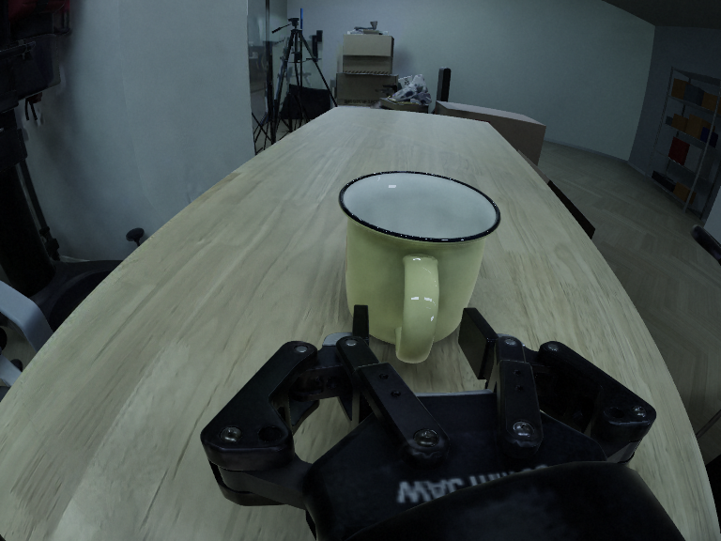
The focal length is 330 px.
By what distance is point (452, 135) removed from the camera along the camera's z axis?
0.72 metres

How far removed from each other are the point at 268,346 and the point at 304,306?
0.142 feet

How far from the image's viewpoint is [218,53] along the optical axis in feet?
4.20

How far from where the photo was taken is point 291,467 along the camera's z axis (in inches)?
2.86

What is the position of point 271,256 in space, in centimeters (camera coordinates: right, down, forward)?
(-7.9, -1.2, 28.6)

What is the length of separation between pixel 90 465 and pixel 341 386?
6.29 inches

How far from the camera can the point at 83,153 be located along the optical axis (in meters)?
0.96

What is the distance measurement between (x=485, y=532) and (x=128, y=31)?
4.462ft

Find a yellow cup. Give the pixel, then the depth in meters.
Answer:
[430, 224], 0.238 meters

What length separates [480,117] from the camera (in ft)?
5.03

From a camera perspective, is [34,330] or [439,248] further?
[34,330]

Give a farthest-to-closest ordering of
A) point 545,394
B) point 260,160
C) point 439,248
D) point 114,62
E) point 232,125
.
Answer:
point 232,125
point 114,62
point 260,160
point 439,248
point 545,394

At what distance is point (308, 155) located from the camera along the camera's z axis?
1.753ft

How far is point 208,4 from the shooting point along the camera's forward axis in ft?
3.49

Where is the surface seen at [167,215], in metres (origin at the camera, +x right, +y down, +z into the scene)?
(-0.815, -0.232, 1.211)

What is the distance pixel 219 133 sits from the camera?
1.49 meters

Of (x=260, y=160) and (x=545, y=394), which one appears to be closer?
(x=545, y=394)

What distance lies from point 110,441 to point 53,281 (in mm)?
1245
